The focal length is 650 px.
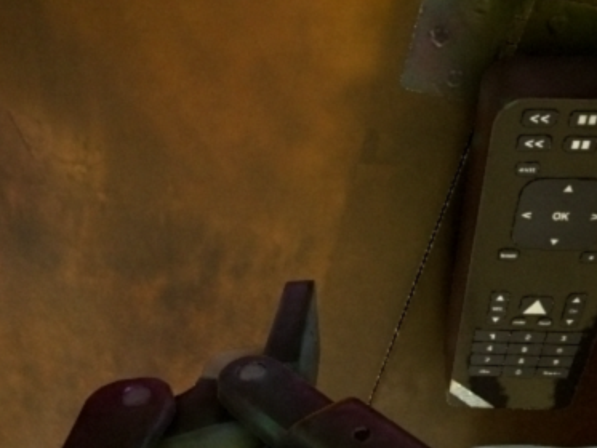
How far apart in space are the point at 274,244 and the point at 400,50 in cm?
10.3

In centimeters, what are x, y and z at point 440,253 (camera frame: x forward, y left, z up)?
(26.7, -5.9, -1.2)

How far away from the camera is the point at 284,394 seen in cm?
10.6

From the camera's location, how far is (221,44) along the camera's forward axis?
0.218m

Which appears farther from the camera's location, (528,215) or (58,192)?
(58,192)

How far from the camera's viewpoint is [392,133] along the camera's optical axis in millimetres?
231

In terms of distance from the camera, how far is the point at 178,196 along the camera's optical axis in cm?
26.6

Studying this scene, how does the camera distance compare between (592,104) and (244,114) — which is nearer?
(592,104)

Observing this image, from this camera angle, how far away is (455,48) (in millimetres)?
206

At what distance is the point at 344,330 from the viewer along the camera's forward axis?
0.307 metres

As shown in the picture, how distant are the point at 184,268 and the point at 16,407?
17.0 centimetres

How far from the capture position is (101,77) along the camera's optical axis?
23.4 centimetres

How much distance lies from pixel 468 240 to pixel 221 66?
0.107 meters

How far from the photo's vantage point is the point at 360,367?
1.065ft

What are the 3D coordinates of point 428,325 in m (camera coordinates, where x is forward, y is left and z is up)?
(0.298, -0.060, -0.047)

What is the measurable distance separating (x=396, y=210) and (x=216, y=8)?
101 millimetres

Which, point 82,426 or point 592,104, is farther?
point 592,104
